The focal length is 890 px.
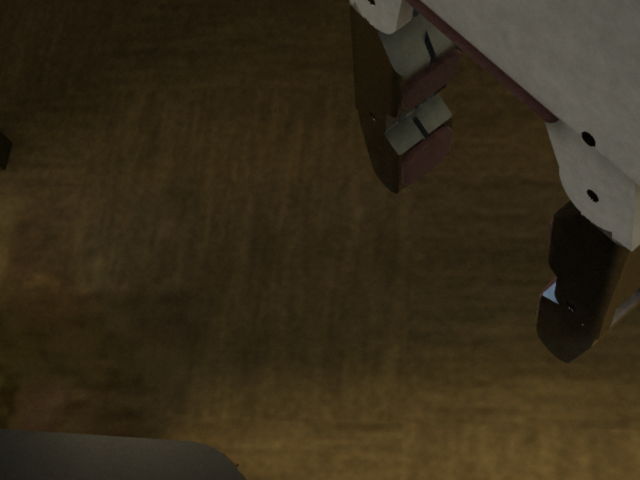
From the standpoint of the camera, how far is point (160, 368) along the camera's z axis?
1217 mm

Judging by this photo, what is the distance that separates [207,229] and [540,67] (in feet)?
3.503

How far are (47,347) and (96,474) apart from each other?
0.393 meters

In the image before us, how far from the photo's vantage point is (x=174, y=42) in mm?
1433

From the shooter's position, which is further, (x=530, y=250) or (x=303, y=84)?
(x=303, y=84)

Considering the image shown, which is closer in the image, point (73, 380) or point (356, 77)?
point (356, 77)

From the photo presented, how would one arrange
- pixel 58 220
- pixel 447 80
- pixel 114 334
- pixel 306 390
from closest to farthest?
1. pixel 447 80
2. pixel 306 390
3. pixel 114 334
4. pixel 58 220

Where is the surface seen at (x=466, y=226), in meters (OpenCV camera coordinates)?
(0.202, -0.019, 1.211)

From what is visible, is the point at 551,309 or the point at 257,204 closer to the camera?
the point at 551,309

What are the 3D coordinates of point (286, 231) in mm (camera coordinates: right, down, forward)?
(-47, -12, 1261)

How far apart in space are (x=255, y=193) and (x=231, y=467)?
0.502 m

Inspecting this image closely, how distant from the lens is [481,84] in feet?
4.249

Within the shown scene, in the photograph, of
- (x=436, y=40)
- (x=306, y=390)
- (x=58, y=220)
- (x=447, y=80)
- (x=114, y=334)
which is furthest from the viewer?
(x=58, y=220)

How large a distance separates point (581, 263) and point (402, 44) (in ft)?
0.348

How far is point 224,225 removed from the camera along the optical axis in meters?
1.284

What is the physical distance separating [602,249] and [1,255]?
118.8 centimetres

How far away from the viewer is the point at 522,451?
3.548ft

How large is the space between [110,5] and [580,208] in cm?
133.9

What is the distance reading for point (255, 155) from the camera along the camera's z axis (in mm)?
1321

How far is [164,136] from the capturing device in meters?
1.364

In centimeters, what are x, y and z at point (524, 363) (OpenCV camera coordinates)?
(26.0, 15.7, 112.3)

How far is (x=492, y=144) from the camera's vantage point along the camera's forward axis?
4.111 ft

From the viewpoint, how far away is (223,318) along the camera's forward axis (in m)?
1.228
